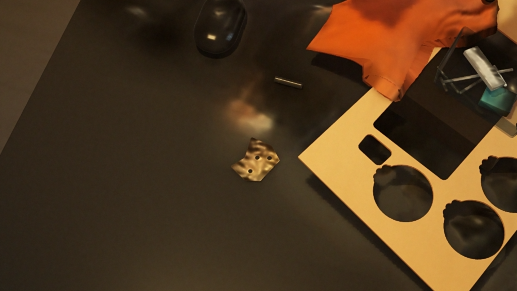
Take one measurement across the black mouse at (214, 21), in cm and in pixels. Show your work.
Actual span ≈ 6.1 cm
Endpoints: (198, 16), (239, 31)
Span in the image = √((239 - 198)² + (31 - 16)²) = 44 px
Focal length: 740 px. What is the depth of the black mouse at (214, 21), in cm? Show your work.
Distance from the camera = focal length × actual span / span in the image = 740 × 6.1 / 44 = 102.6 cm
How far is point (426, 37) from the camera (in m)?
0.95
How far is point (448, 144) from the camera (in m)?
0.95
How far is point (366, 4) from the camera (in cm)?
100.0
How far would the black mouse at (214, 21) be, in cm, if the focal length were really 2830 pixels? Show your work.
Distance from the camera = focal length × actual span / span in the image = 2830 × 6.1 / 44 = 392.3 cm
